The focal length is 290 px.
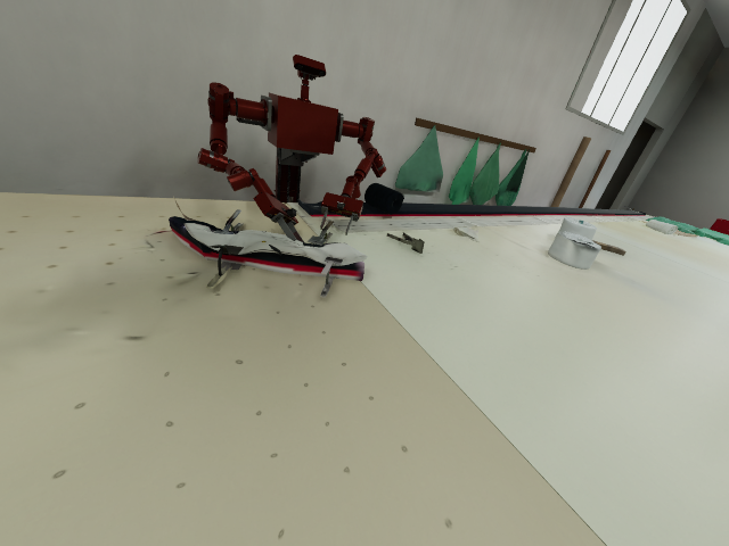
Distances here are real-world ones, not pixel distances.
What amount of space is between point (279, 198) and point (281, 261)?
3.654 feet

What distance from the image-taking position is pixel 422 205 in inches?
73.00

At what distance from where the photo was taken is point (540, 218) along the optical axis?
2.292 meters

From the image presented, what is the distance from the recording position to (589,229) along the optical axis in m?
1.638

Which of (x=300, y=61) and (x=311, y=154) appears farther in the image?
(x=311, y=154)

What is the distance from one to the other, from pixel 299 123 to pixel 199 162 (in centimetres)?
52.1

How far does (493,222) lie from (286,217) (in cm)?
144.7

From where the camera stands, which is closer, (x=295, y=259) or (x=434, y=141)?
(x=295, y=259)

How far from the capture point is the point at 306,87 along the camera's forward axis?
1470 mm

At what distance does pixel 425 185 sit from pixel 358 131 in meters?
1.230

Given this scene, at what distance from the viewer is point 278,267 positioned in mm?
894

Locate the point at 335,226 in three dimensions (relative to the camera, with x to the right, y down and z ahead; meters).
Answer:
(-0.125, -0.200, 1.286)

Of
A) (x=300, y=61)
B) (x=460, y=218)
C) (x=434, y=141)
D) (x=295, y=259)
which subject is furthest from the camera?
(x=434, y=141)

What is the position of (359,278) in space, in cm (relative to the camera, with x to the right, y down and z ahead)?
(-1.6, 1.6, 93.4)

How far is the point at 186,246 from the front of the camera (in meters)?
0.942

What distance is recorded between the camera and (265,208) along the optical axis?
0.964 meters

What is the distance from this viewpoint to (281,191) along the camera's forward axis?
1888 millimetres
